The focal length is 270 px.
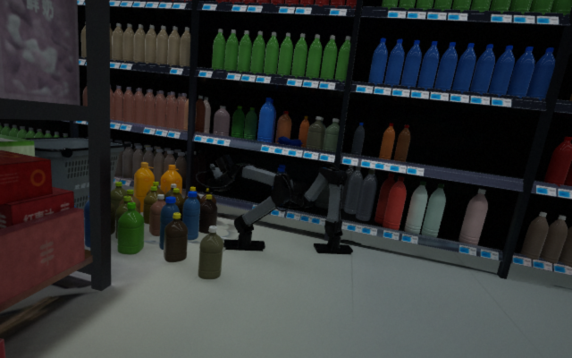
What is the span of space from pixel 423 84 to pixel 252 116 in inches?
39.45

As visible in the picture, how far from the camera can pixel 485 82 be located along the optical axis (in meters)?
1.278

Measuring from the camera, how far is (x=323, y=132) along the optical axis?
1.542 m

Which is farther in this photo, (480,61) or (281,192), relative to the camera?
(480,61)

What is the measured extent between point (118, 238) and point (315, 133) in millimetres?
1069

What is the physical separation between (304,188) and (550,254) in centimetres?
124.7

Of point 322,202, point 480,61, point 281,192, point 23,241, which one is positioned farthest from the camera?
point 322,202

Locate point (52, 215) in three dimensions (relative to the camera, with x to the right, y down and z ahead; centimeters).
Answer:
(-65.3, 10.1, 76.7)

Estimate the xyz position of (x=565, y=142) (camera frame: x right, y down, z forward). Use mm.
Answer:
(1288, -167, 1265)

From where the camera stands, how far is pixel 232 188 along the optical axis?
78.81 inches

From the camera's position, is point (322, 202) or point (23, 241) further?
point (322, 202)

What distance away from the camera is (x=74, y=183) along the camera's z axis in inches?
53.21

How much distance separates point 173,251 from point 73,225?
38.9 centimetres

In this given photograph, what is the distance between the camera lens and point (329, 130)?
1.505 metres

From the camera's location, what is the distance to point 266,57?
1.500 metres

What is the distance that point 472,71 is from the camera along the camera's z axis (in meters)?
1.291

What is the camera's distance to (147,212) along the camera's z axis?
146.0 cm
